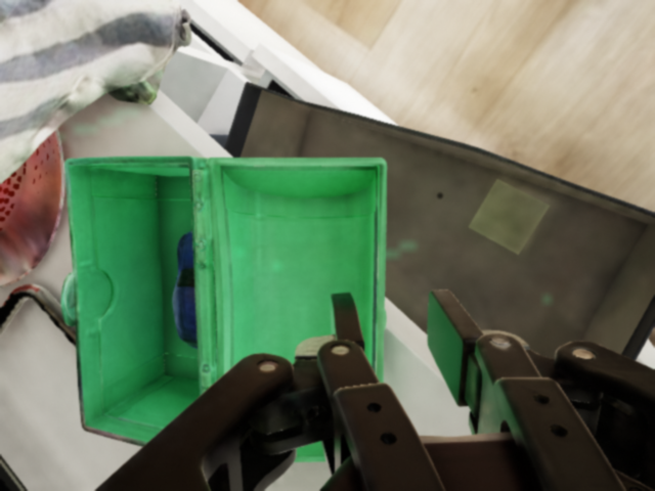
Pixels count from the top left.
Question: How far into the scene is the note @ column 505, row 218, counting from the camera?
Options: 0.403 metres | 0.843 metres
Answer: 0.403 metres

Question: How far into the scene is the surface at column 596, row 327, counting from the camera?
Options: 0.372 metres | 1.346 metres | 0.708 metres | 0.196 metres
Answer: 0.372 metres

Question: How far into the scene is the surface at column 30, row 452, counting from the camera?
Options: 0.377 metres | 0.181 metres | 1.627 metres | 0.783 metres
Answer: 0.377 metres

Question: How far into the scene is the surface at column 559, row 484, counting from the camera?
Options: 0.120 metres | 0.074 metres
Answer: 0.074 metres

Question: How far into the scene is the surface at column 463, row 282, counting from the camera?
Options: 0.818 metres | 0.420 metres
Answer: 0.420 metres

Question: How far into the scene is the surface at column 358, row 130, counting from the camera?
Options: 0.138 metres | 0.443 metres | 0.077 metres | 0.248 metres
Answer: 0.443 metres

